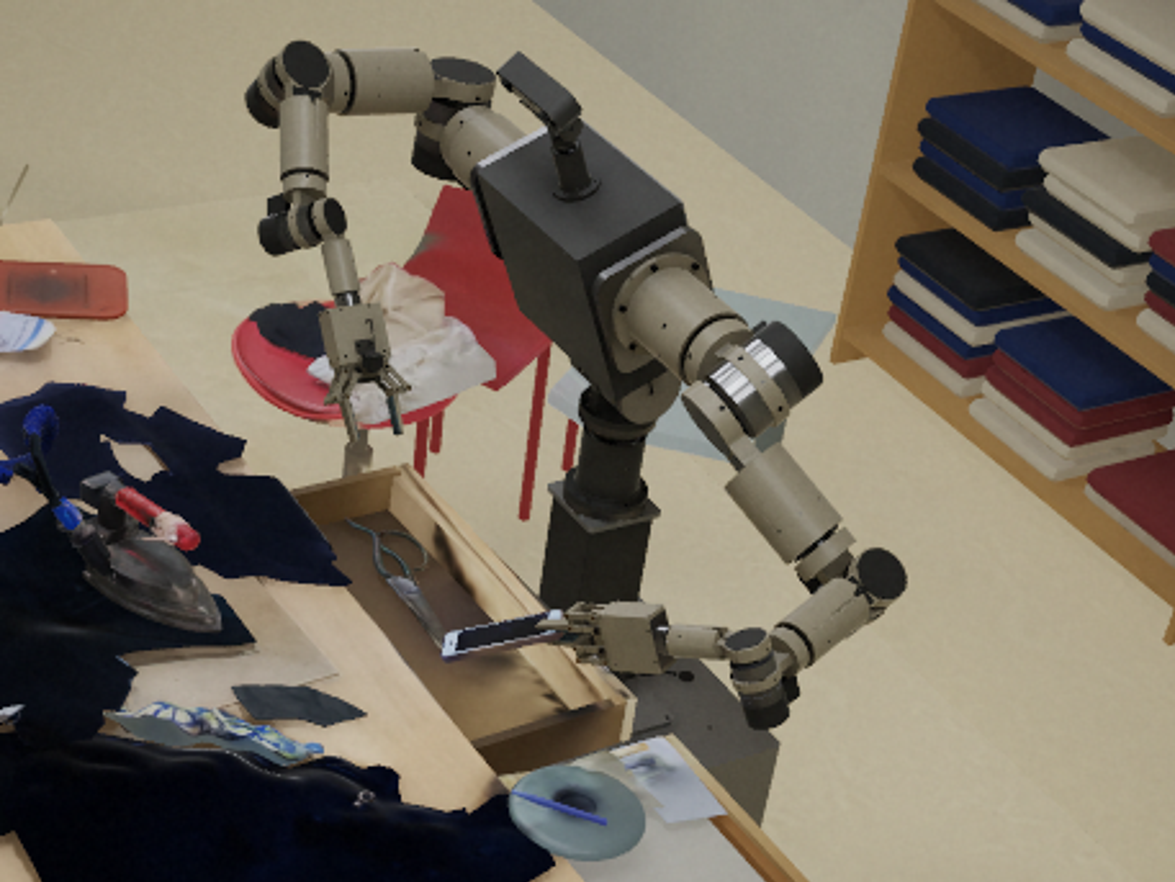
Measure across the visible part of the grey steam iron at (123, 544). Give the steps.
Actual size ≈ 23.4 cm
Edges: (62, 504), (215, 604)
Apparent size = sqrt((215 - 62)^2 + (604 - 504)^2) = 183 px
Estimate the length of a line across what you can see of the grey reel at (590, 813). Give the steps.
Actual size ≈ 17.0 cm
Edges: (509, 813), (645, 813)
Apparent size = 645 - 509 = 136 px
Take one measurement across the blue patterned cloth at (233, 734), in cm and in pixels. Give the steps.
Actual size ≈ 25.7 cm
Edges: (110, 712), (323, 750)
Apparent size = sqrt((323 - 110)^2 + (750 - 712)^2) = 216 px
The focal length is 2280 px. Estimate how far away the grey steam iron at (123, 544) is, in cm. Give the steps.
Distance from the camera = focal length * actual size / apparent size = 2280 * 23.4 / 183 = 291.5 cm
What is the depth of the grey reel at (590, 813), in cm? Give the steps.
Distance from the camera = focal length * actual size / apparent size = 2280 * 17.0 / 136 = 285.0 cm
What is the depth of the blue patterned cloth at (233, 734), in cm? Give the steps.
Distance from the camera = focal length * actual size / apparent size = 2280 * 25.7 / 216 = 271.3 cm
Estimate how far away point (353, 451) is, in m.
4.184
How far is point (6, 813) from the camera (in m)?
2.625
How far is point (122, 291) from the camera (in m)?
3.645
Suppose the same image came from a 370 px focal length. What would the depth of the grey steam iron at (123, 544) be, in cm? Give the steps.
Distance from the camera = focal length * actual size / apparent size = 370 * 23.4 / 183 = 47.3 cm
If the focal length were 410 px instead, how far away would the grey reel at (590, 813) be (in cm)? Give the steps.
Distance from the camera = focal length * actual size / apparent size = 410 * 17.0 / 136 = 51.2 cm
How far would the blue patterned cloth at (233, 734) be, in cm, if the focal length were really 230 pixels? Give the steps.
Distance from the camera = focal length * actual size / apparent size = 230 * 25.7 / 216 = 27.4 cm
